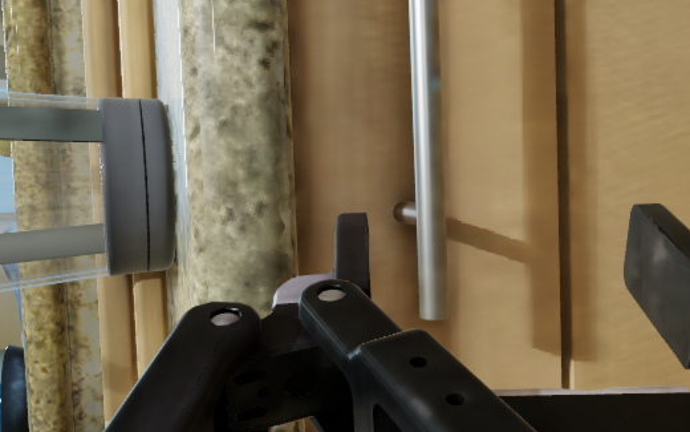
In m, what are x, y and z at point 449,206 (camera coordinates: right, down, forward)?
(0.042, -0.004, 0.281)

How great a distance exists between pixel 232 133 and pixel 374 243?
0.258 ft

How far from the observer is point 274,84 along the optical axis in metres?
0.23

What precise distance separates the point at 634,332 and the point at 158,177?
22.0cm

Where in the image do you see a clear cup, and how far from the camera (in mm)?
[61,180], 253 mm

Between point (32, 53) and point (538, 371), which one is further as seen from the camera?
point (32, 53)

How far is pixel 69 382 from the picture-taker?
2.206ft

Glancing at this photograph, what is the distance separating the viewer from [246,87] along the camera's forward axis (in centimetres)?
22.3

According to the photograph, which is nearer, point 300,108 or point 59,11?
point 300,108

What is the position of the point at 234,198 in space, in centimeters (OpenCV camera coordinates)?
(-3.6, -0.6, 22.4)

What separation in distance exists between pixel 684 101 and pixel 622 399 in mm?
260

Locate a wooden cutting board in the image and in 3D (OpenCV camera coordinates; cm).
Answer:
(136,24), at (-10.1, -9.2, 33.0)

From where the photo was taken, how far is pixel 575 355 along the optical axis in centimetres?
30.5

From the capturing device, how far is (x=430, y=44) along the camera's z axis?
24.1 cm

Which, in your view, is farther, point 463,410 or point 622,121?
point 622,121

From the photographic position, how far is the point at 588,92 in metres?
0.30

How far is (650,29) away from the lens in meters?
0.31

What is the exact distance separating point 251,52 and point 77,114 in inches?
3.33

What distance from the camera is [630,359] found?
31.5 cm
